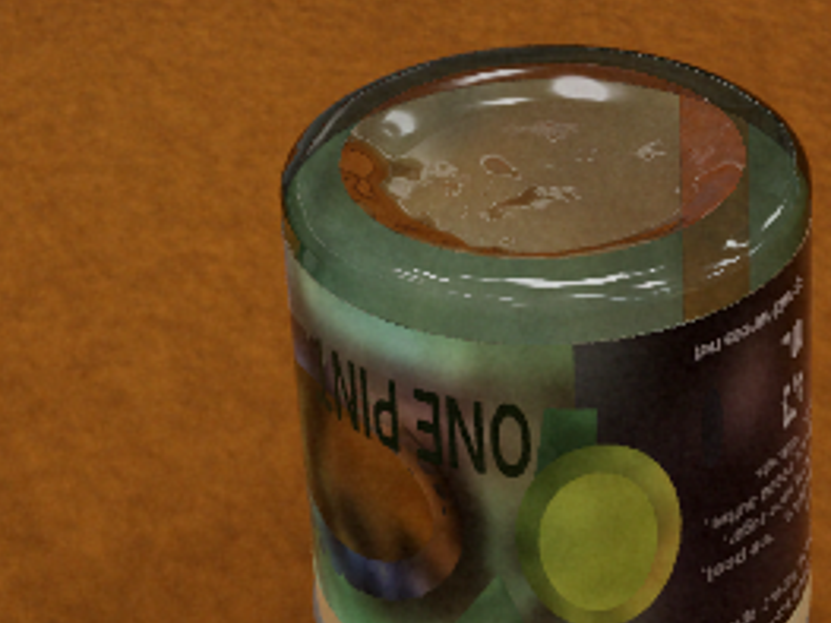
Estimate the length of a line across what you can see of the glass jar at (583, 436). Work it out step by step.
True span ≈ 8.1 cm
Edge pixels: (300, 436), (812, 436)
Span in pixels = 812 − 300 = 512 px
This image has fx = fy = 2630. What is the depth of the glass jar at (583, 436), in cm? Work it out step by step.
Distance from the camera = focal length × true span / span in pixels = 2630 × 8.1 / 512 = 41.6 cm
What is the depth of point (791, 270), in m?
0.402
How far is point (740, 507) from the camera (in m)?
0.408
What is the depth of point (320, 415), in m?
0.424
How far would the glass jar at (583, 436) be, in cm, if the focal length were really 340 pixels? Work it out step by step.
Distance from the camera = focal length × true span / span in pixels = 340 × 8.1 / 512 = 5.4 cm
